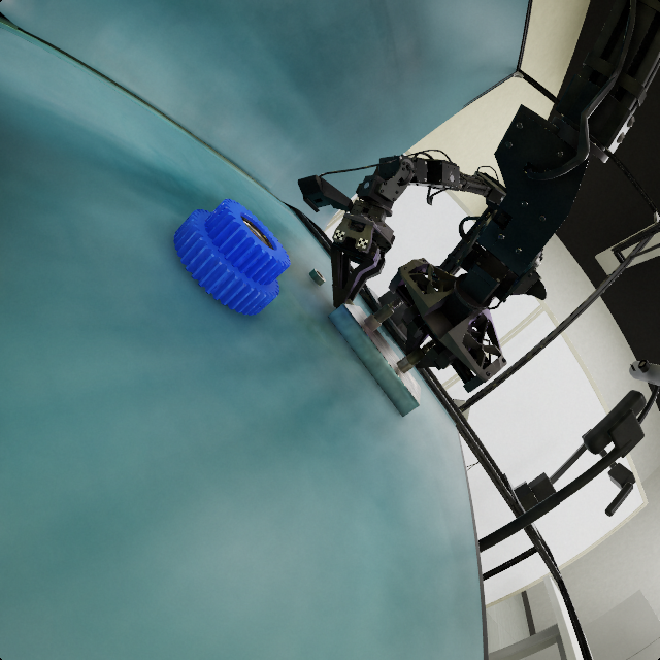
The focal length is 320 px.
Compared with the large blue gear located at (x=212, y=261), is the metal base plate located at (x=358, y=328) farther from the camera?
yes

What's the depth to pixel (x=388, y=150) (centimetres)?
Measured from the camera, pixel (x=388, y=150) is 88.3 cm away.

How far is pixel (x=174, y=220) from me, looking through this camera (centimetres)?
The depth at pixel (x=174, y=220) is 20.4 cm.

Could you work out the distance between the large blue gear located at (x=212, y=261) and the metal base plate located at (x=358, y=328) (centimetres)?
The distance of the large blue gear located at (x=212, y=261) from the metal base plate located at (x=358, y=328) is about 22.4 cm.

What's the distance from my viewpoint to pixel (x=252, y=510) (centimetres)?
The picture puts pixel (x=252, y=510) at a depth of 10.1 cm.

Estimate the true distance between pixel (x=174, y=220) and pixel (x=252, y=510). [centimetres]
Straight-line distance, pixel (x=174, y=220) to pixel (x=252, y=510): 19.7 cm.

